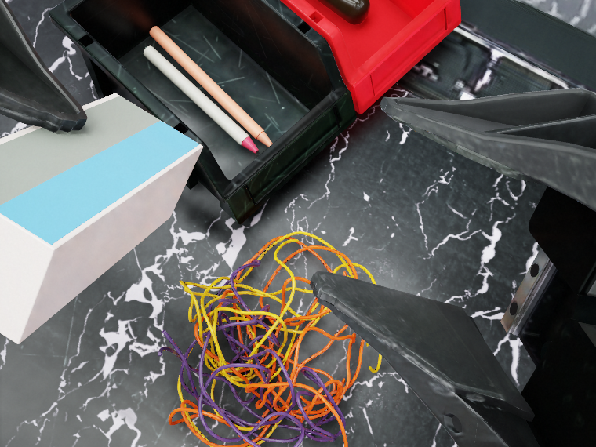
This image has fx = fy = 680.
Between the light orange writing utensil at <238, 116> and the yellow cable at <191, 294>, the one closer to the camera is the yellow cable.
Between the spot at <149, 391> and the spot at <511, 91>, the one closer to the camera is the spot at <149, 391>.
Between the spot at <530, 397> and the orange cable at <326, 347>, the one closer to the camera is the spot at <530, 397>.
Between the purple cable at <238, 398> and the spot at <35, 214>, the one closer to the camera is the spot at <35, 214>.
Between the spot at <232, 16> and the spot at <68, 431>, the one closer to the camera is the spot at <68, 431>.
Along the camera's viewing axis, the spot at <41, 387> is 0.44 m out.
A straight line from the orange cable at <326, 347> to the purple cable at <238, 398> would be 0.07 m long.
The distance of the spot at <68, 431> from the yellow cable at <191, 294> is about 0.13 m.
